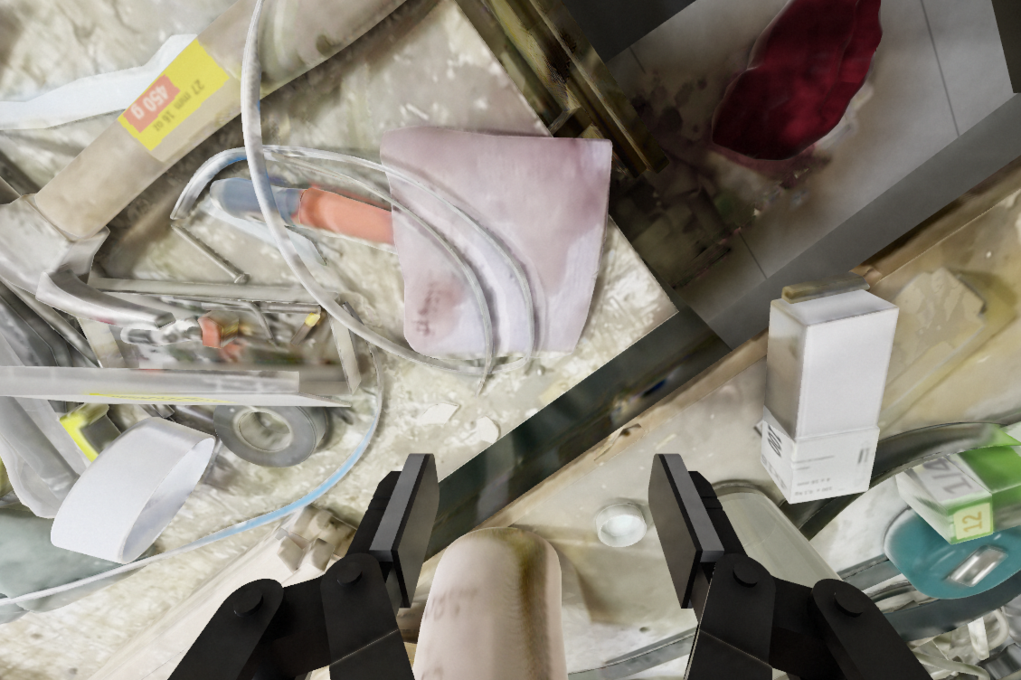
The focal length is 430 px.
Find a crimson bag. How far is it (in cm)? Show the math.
Location: (824, 65)
Endpoints: (757, 37), (851, 99)
Size in the image = sqrt((851 - 757)^2 + (99 - 37)^2) = 113 px
Physical size: about 21.6 cm
Depth = focal length * physical size / size in the image = 430 * 21.6 / 113 = 82.2 cm
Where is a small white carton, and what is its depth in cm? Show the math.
Location: (822, 453)
Endpoints: (821, 499), (836, 275)
Size in the image = sqrt((836 - 821)^2 + (499 - 275)^2) = 225 px
Physical size: about 11.1 cm
Depth = focal length * physical size / size in the image = 430 * 11.1 / 225 = 21.2 cm
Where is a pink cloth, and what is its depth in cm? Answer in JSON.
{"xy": [559, 218], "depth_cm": 22.6}
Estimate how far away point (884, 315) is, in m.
0.170
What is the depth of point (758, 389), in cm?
22.1
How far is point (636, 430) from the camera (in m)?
0.230
